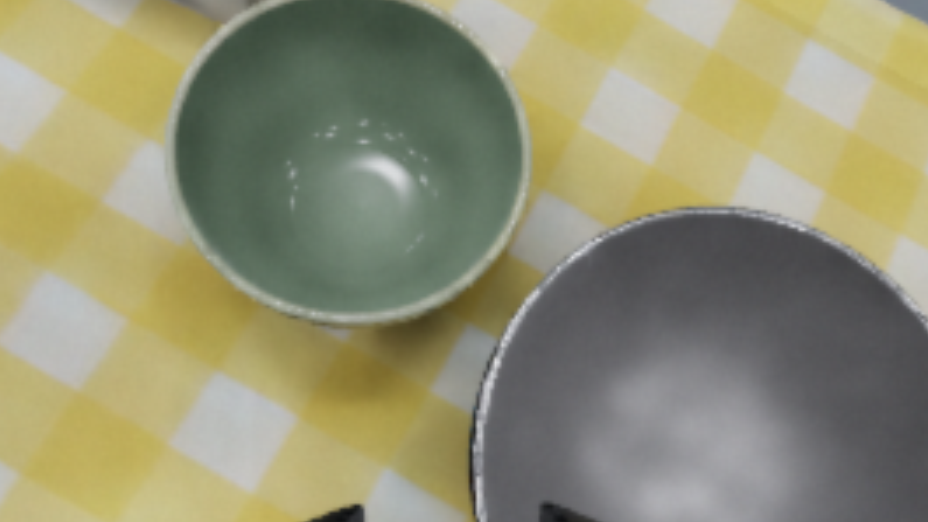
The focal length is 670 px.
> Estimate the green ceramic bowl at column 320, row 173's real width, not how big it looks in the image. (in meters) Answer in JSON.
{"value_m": 0.094}
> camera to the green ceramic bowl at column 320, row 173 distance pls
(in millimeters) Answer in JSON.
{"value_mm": 218}
